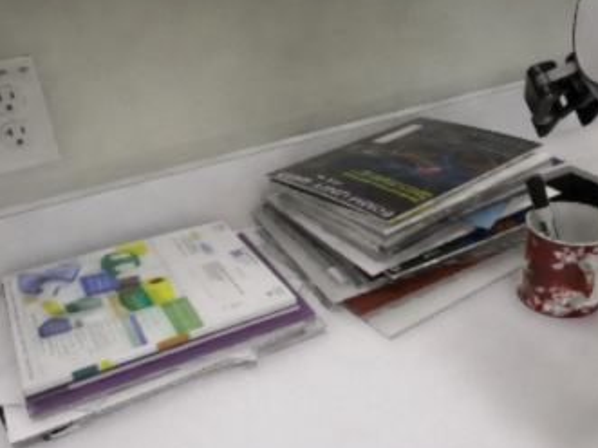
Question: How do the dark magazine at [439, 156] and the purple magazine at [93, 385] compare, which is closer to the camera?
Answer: The purple magazine.

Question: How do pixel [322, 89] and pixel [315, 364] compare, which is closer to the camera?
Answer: Pixel [315, 364].

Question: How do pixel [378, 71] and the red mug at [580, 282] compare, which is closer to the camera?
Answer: The red mug at [580, 282].

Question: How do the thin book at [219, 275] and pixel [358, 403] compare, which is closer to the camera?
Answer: Pixel [358, 403].

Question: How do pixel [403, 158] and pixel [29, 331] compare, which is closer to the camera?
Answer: Pixel [29, 331].

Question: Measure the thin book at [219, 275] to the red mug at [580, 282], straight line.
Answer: 15.0 inches.

